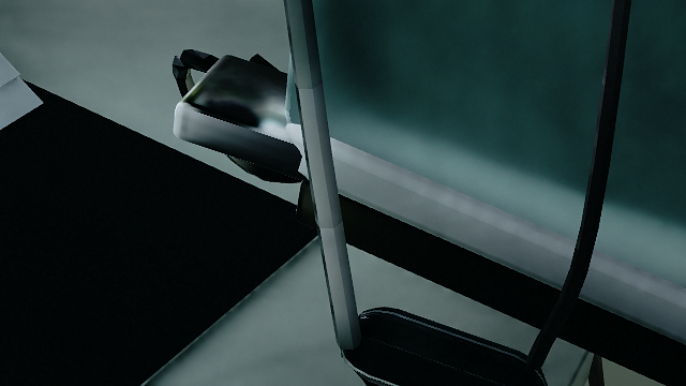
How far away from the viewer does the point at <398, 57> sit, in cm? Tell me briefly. Depth: 51.4cm.
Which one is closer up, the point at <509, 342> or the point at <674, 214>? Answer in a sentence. The point at <674, 214> is nearer the lens.
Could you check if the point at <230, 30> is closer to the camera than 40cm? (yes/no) No
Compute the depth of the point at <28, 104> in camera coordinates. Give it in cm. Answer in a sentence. It's 78.1cm away.
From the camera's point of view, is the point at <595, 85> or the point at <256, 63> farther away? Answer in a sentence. The farther one is the point at <256, 63>.
